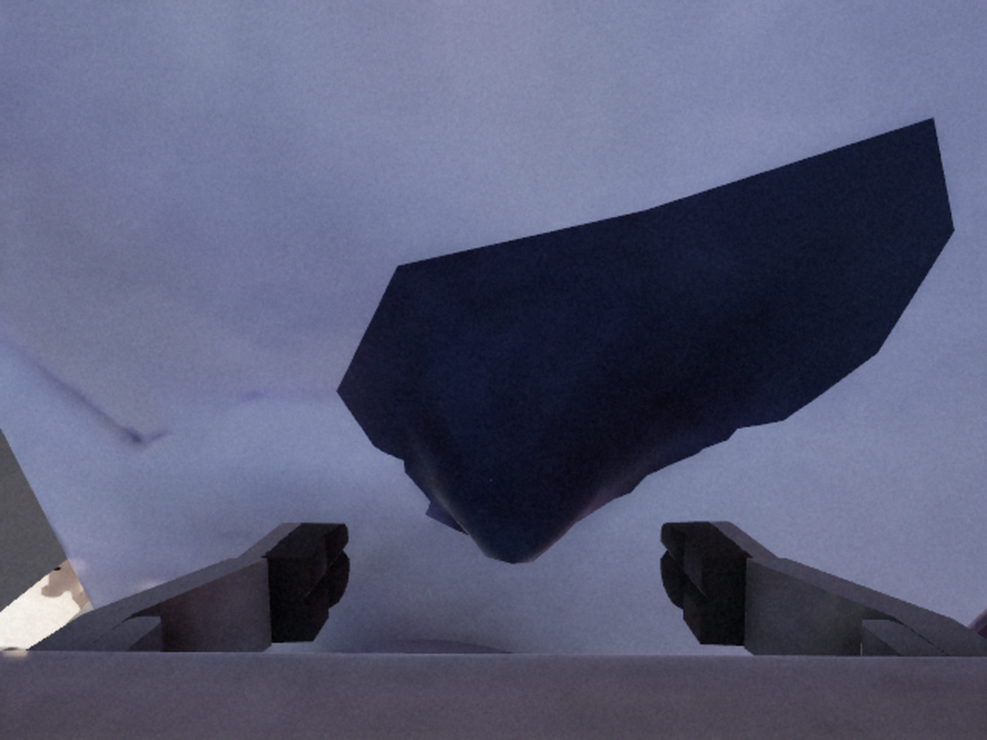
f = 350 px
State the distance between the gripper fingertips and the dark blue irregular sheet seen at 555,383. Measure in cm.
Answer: I'd put it at 5.3 centimetres.
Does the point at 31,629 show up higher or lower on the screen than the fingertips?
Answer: The point at 31,629 is lower in the photo.
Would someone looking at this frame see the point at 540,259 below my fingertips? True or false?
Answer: False.
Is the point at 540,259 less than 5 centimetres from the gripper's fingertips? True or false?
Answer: false
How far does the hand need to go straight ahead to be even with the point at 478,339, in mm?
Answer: It's 36 millimetres.
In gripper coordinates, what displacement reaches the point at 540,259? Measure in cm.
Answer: The gripper should go 1.2 centimetres to the right, 7.9 centimetres up and 3.4 centimetres forward.
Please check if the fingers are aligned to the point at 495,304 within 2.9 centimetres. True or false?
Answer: false
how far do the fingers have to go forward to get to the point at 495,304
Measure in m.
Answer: Still 0.037 metres.
